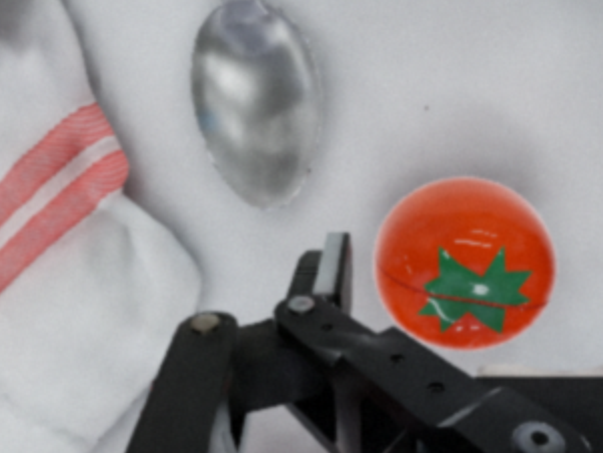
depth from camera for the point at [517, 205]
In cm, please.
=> 15.9 centimeters
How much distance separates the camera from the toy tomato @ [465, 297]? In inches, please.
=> 6.2 inches
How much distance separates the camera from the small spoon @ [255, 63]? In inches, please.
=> 7.1 inches
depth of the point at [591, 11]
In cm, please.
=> 16.2 centimeters
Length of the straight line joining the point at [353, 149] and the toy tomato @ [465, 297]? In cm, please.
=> 6.6 centimeters
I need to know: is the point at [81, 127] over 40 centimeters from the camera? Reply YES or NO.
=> NO
